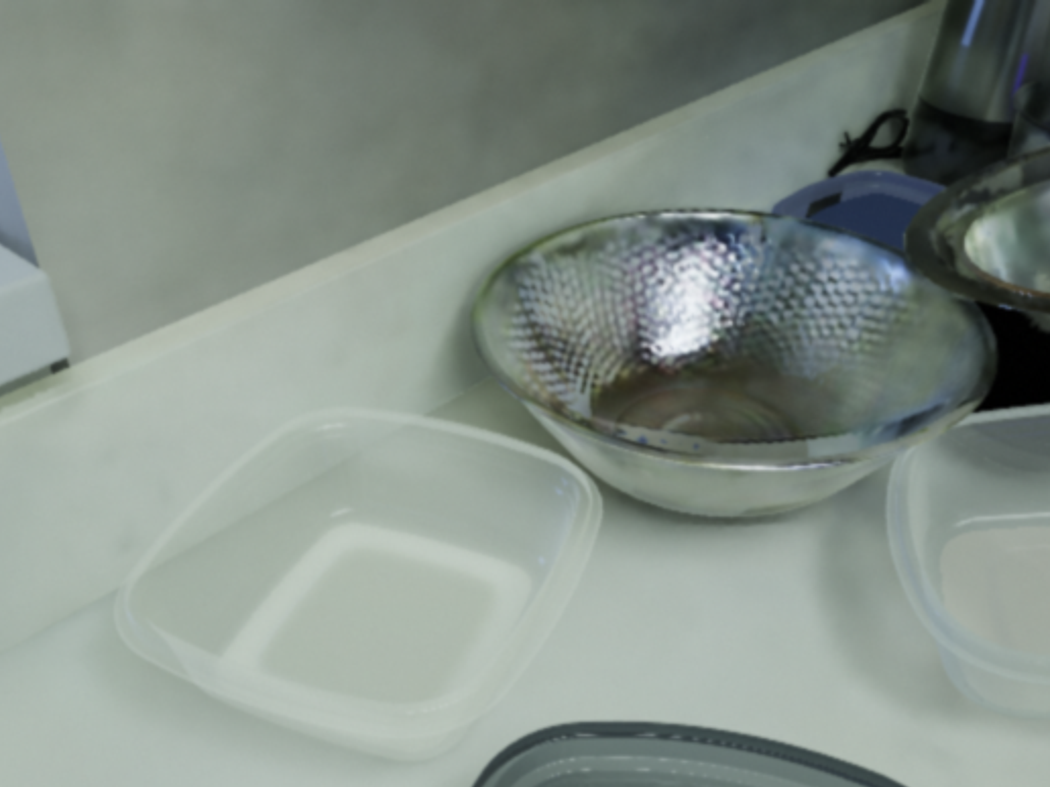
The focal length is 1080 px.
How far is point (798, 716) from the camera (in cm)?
45.0
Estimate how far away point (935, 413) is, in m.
0.524
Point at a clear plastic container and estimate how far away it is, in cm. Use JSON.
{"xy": [373, 639], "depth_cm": 48.5}
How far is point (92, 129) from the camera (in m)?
0.433
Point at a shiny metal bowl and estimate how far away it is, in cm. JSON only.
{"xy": [757, 385], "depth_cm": 64.0}
